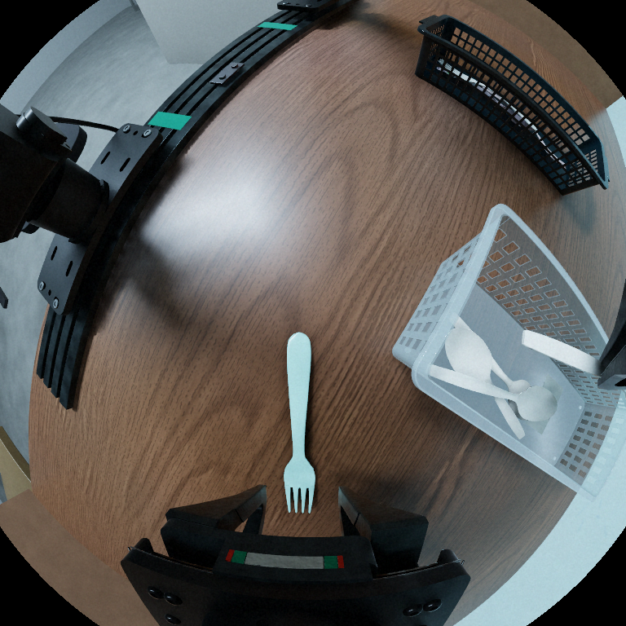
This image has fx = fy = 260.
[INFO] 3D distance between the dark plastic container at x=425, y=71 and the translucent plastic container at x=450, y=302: 0.35 m
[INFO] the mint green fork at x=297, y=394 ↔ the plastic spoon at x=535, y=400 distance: 0.24 m
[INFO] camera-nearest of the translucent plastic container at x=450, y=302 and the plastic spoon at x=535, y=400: the translucent plastic container
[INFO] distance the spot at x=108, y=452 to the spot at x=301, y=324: 0.26 m
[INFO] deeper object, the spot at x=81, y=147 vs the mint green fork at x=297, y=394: the spot at x=81, y=147
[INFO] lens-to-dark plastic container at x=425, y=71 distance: 0.22 m
